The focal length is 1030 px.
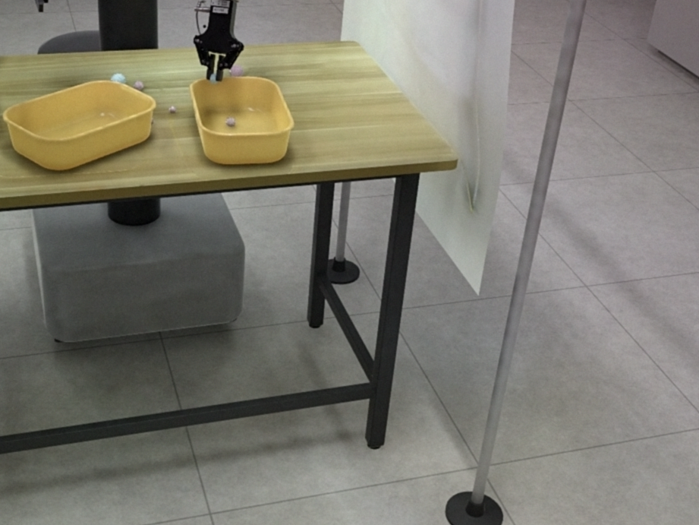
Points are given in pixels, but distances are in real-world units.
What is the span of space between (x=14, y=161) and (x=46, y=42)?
4.276 feet

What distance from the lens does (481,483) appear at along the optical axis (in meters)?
2.089

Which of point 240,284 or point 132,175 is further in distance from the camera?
point 240,284

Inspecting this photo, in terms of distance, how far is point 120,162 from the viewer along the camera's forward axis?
5.788 ft

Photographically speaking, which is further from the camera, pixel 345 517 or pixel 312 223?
pixel 312 223

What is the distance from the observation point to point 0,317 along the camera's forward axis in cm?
258.3

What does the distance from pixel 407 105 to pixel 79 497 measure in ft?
3.397

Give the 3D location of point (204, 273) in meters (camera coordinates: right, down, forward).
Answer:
(-0.342, 0.025, 2.430)

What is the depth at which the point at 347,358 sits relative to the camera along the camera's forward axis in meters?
2.560

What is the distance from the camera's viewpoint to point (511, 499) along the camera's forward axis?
220.1 cm

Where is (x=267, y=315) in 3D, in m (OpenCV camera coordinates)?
(-0.213, 0.138, 2.686)

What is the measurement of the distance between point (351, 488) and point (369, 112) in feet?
2.590

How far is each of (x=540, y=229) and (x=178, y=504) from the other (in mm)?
1543

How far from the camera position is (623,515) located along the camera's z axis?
7.184 feet

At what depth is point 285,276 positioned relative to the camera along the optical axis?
2.849 meters

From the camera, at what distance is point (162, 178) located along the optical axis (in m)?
1.726

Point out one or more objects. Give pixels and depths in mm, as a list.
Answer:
- orange bin (236, 98): 1961 mm

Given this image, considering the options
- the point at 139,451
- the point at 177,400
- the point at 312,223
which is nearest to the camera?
the point at 139,451
